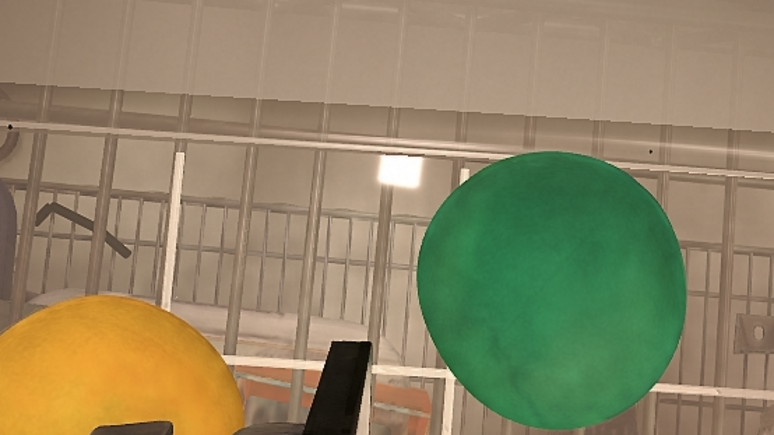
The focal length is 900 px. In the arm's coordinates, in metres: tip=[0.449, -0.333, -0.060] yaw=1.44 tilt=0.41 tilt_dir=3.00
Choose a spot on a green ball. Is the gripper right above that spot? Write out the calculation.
Green ball: pixel (562, 269)
Spot straight below the gripper: (567, 367)
Offset right in the image ≈ -0.003 m
Offset up in the image ≈ 0.022 m
Image right, in the arm's axes = (cos(yaw), sin(yaw)) = (cos(1.44), sin(1.44)) = (0.130, 0.991)
Image up, in the arm's axes = (-sin(yaw), cos(yaw)) = (-0.991, 0.130)
Move = offset right · image right + offset up · image up = -0.003 · (0.130, 0.991) + 0.022 · (-0.991, 0.130) = (-0.022, 0.000) m
New position = tip + move = (0.449, -0.333) + (-0.022, 0.000) = (0.427, -0.333) m
Length of the move = √((-0.022)² + 0.000²) = 0.022 m
Lined up (within 0.02 m)? 0.022 ≥ 0.02, so no
